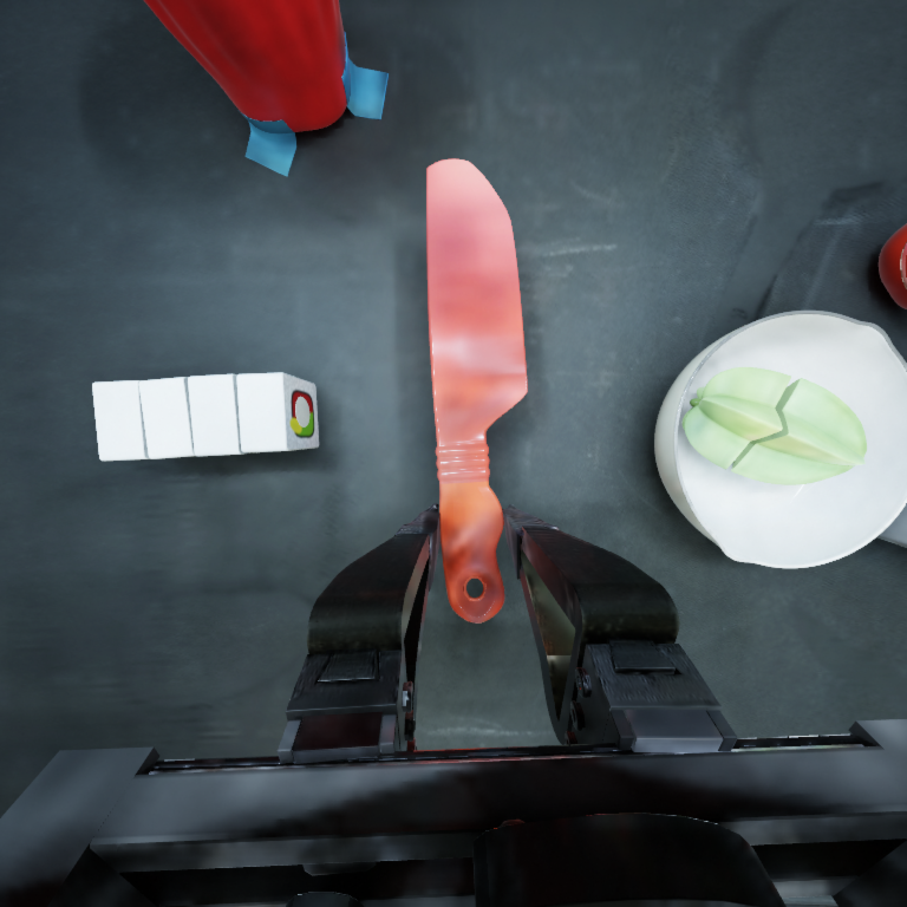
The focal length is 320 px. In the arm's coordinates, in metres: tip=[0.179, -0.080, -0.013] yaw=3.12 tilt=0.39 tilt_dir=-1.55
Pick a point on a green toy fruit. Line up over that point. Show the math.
Green toy fruit: pixel (814, 411)
Going straight down, the gripper lands at: (466, 498)
Gap right in the picture ≈ 0.157 m
Gap up in the picture ≈ 0.044 m
Picture right, in the arm's axes = (cos(yaw), sin(yaw)) = (cos(3.12), sin(3.12)) = (-1.000, 0.022)
Picture up, in the arm's axes = (-sin(yaw), cos(yaw)) = (-0.022, -1.000)
Move = gap right * picture right + gap up * picture up = 0.157 * (-1.000, 0.022) + 0.044 * (-0.022, -1.000) = (-0.158, -0.041) m
New position = tip + move = (0.179, -0.080) + (-0.158, -0.041) = (0.021, -0.121) m
Length of the move = sqrt((-0.158)^2 + (-0.041)^2) = 0.163 m
Lined up before the move (within 0.02 m)? 0.163 >= 0.02, so no
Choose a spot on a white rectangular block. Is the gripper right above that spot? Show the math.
White rectangular block: pixel (289, 419)
Going straight down, the gripper lands at: (466, 498)
Gap right in the picture ≈ -0.085 m
Gap up in the picture ≈ 0.045 m
Picture right, in the arm's axes = (cos(yaw), sin(yaw)) = (cos(3.12), sin(3.12)) = (-1.000, 0.022)
Picture up, in the arm's axes = (-sin(yaw), cos(yaw)) = (-0.022, -1.000)
Move = gap right * picture right + gap up * picture up = -0.085 * (-1.000, 0.022) + 0.045 * (-0.022, -1.000) = (0.084, -0.047) m
New position = tip + move = (0.179, -0.080) + (0.084, -0.047) = (0.263, -0.127) m
Length of the move = sqrt(0.084^2 + (-0.047)^2) = 0.096 m
Lined up (within 0.02 m)? 0.096 >= 0.02, so no
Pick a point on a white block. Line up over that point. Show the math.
White block: pixel (167, 436)
Going straight down, the gripper lands at: (466, 498)
Gap right in the picture ≈ -0.141 m
Gap up in the picture ≈ 0.039 m
Picture right, in the arm's axes = (cos(yaw), sin(yaw)) = (cos(3.12), sin(3.12)) = (-1.000, 0.022)
Picture up, in the arm's axes = (-sin(yaw), cos(yaw)) = (-0.022, -1.000)
Move = gap right * picture right + gap up * picture up = -0.141 * (-1.000, 0.022) + 0.039 * (-0.022, -1.000) = (0.140, -0.042) m
New position = tip + move = (0.179, -0.080) + (0.140, -0.042) = (0.319, -0.122) m
Length of the move = sqrt(0.140^2 + (-0.042)^2) = 0.146 m
Lined up before the move (within 0.02 m)? 0.146 >= 0.02, so no
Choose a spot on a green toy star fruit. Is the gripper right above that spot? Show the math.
Green toy star fruit: pixel (738, 422)
Going straight down, the gripper lands at: (466, 498)
Gap right in the picture ≈ 0.123 m
Gap up in the picture ≈ 0.040 m
Picture right, in the arm's axes = (cos(yaw), sin(yaw)) = (cos(3.12), sin(3.12)) = (-1.000, 0.022)
Picture up, in the arm's axes = (-sin(yaw), cos(yaw)) = (-0.022, -1.000)
Move = gap right * picture right + gap up * picture up = 0.123 * (-1.000, 0.022) + 0.040 * (-0.022, -1.000) = (-0.124, -0.037) m
New position = tip + move = (0.179, -0.080) + (-0.124, -0.037) = (0.055, -0.117) m
Length of the move = sqrt((-0.124)^2 + (-0.037)^2) = 0.129 m
Lined up (within 0.02 m)? 0.129 >= 0.02, so no
